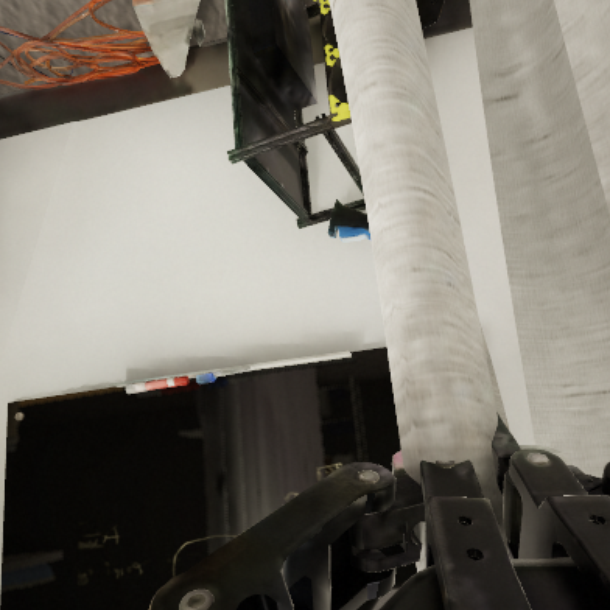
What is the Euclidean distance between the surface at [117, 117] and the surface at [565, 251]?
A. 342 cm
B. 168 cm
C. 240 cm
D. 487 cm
B. 168 cm
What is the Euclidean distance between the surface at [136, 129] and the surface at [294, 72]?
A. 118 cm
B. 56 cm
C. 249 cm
B. 56 cm
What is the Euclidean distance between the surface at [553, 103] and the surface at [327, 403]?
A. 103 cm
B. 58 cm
A. 103 cm
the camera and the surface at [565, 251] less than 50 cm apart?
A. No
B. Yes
B. Yes
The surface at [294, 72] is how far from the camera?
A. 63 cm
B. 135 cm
B. 135 cm
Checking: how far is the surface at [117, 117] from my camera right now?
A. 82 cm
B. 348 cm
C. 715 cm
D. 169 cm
D. 169 cm
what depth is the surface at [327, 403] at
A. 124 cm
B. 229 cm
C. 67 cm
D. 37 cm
A. 124 cm
